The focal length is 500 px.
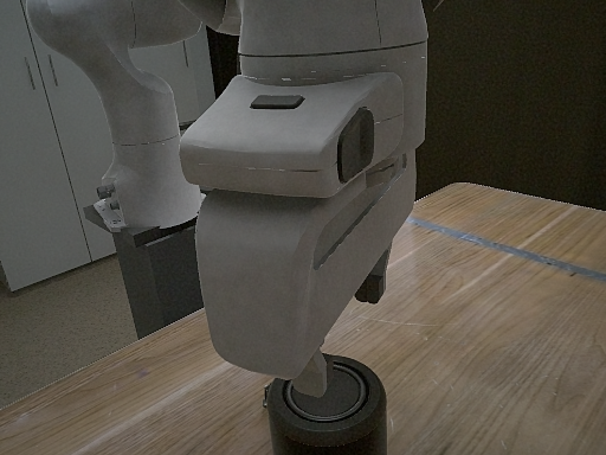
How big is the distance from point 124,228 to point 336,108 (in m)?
0.712

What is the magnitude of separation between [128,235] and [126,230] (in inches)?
0.50

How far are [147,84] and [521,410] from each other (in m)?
0.653

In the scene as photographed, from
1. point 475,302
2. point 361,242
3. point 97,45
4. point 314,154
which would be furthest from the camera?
point 97,45

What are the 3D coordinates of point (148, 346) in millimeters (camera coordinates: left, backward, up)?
(172, -553, -133)

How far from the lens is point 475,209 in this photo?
84.2 centimetres

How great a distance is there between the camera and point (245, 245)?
183 millimetres

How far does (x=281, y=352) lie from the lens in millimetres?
188

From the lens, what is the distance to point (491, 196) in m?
0.891

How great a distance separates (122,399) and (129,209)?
405 millimetres

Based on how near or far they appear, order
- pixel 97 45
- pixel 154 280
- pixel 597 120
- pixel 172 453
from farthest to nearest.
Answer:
1. pixel 597 120
2. pixel 154 280
3. pixel 97 45
4. pixel 172 453

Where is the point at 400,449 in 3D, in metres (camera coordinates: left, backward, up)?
(-0.079, -0.402, -0.180)

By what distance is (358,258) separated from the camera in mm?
250

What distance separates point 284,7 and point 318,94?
0.037 m

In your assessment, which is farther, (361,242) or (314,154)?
(361,242)

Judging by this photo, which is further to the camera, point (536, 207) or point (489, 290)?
point (536, 207)

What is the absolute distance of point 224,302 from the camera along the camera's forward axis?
193 mm

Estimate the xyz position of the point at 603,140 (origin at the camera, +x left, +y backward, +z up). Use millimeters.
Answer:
(-1116, -1846, 324)

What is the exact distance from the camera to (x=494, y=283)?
0.622 metres

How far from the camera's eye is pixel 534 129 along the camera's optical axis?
2.019 metres

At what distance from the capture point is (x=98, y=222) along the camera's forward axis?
0.889 metres

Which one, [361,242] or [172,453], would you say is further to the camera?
[172,453]

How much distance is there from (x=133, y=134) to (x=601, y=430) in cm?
70.0
